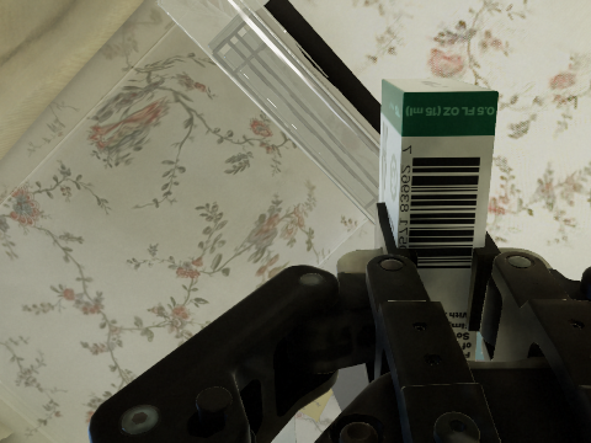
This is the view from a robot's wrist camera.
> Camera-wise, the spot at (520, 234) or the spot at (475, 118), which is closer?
The spot at (475, 118)
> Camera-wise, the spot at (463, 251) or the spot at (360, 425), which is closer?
The spot at (360, 425)
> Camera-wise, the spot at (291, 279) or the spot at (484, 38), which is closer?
The spot at (291, 279)
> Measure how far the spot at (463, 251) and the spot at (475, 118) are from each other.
About 3 cm
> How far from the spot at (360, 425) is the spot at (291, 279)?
About 4 cm
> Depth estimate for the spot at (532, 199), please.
About 56 cm
